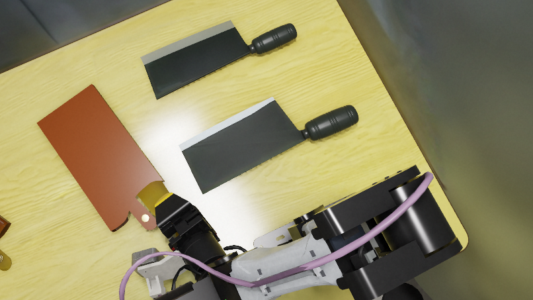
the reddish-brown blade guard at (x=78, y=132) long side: 26.8 cm
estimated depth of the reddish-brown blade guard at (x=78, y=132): 96.5 cm
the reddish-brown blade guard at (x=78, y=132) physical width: 11.8 cm
